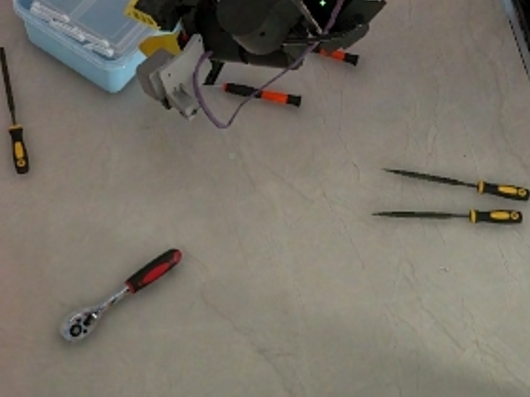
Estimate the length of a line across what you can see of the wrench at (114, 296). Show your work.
True span ≈ 15.1 cm
Endpoints: (62, 336), (178, 249)
Apparent span = √((178 − 62)² + (336 − 249)²) = 145 px
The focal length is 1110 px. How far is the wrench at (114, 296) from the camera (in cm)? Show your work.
Distance from the camera = focal length × true span ÷ apparent span = 1110 × 15.1 ÷ 145 = 115.6 cm
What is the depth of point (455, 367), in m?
1.179
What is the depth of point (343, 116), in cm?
132.5
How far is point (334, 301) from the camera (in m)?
1.203
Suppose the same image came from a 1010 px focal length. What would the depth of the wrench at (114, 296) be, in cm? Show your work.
Distance from the camera = focal length × true span ÷ apparent span = 1010 × 15.1 ÷ 145 = 105.2 cm
